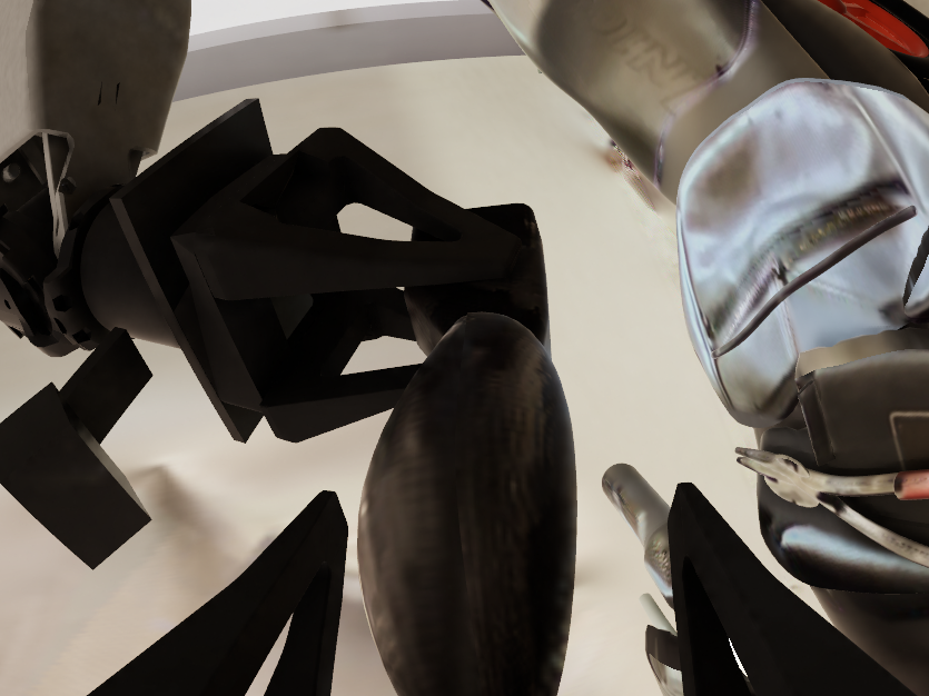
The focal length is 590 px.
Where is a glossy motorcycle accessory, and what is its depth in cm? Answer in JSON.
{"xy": [494, 654], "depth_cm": 7.9}
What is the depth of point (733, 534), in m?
0.095
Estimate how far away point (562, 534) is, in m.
0.099
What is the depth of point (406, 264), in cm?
14.1
